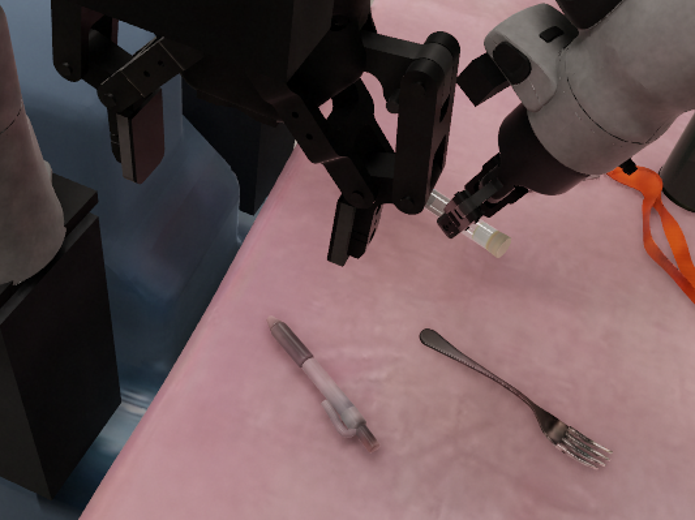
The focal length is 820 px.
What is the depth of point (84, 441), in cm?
93.2
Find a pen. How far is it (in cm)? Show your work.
Location: (333, 394)
Opposite edges: (269, 316), (371, 452)
Span in the image = sqrt((371 - 269)**2 + (452 - 316)**2) = 170 px
Real span ~ 14.4 cm
Depth = focal length * real span / span in the image = 820 * 14.4 / 170 = 69.5 cm
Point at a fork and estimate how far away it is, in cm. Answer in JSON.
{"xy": [548, 421], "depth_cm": 67.5}
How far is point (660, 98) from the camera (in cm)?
49.7
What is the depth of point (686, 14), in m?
0.456
